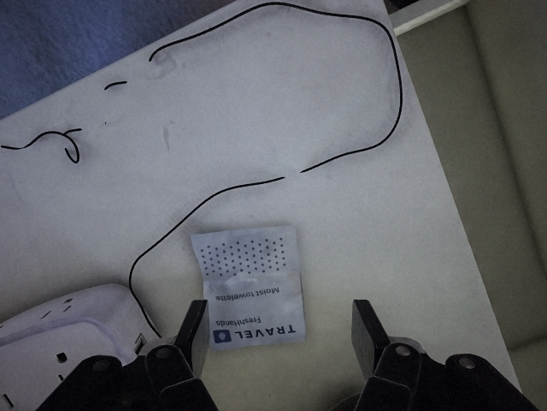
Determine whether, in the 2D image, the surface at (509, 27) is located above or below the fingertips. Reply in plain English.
The surface at (509, 27) appears above the fingertips in the 2D image.
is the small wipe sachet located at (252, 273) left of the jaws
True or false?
True.
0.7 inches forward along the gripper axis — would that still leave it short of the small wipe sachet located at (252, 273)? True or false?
True.
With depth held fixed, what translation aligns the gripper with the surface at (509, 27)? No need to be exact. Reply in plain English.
The in-plane displacement between the gripper axis and the surface at (509, 27) amounts to 8 inches to the right and 6 inches up.
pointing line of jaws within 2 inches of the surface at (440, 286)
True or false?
False.
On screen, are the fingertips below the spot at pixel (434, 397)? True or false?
False.
